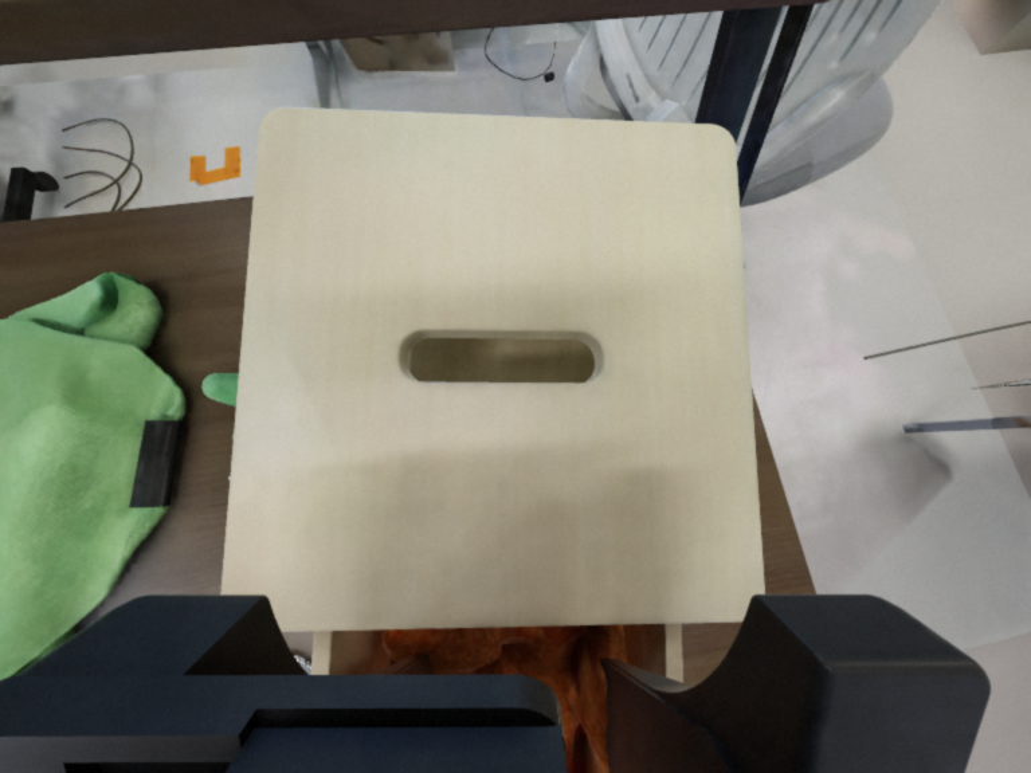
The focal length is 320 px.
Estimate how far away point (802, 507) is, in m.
0.907
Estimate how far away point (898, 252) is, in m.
1.090
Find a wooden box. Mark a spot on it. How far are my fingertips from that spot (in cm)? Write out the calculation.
Where the fingertips would meet: pixel (509, 656), depth ≈ 12.8 cm
Wooden box: pixel (407, 456), depth ≈ 8.8 cm
Ahead = object depth - fingertip depth = 8.8 - 12.8 = -4.0 cm
Right of the fingertips ≈ -2.7 cm
Down from the fingertips ≈ -9.0 cm
Total distance = √(ahead² + right² + down²) = √((-4.0)² + (-2.7)² + (-9.0)²) = 10.2 cm
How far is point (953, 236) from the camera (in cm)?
111.4
